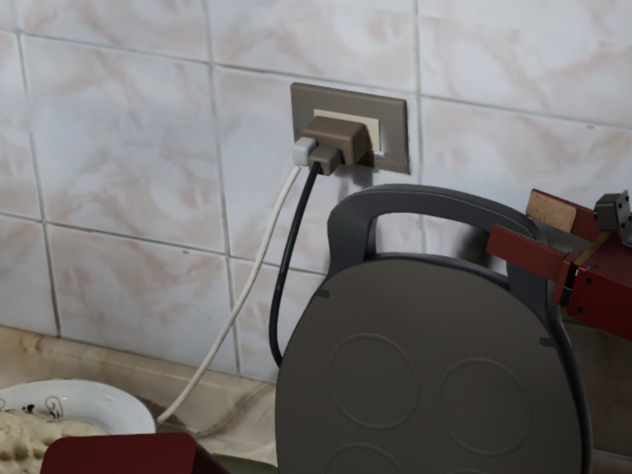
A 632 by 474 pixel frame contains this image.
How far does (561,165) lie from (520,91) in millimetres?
75

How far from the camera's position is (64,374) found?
2.326 m

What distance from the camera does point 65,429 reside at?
7.314 feet

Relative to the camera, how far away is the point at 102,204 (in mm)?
2228

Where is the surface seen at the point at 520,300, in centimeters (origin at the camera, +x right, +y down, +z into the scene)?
(16.4, 5.1, 184.6)

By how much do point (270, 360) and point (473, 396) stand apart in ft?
1.257

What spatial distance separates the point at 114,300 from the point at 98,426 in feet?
0.426

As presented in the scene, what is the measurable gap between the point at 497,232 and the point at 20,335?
72.7 centimetres

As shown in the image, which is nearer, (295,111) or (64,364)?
(295,111)

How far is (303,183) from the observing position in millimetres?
2111

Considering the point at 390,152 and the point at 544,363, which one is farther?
the point at 390,152

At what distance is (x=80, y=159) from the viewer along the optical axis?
2.213 m

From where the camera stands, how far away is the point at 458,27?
196.0cm

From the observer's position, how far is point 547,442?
73.69 inches

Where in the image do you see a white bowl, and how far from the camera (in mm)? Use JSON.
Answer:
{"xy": [71, 406], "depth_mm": 2247}

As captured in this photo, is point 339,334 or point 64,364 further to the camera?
point 64,364

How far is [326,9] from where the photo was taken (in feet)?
6.590

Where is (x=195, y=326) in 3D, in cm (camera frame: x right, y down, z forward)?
(-11.7, 8.7, 225.2)

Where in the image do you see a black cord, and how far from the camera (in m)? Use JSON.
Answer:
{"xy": [318, 165], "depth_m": 2.003}
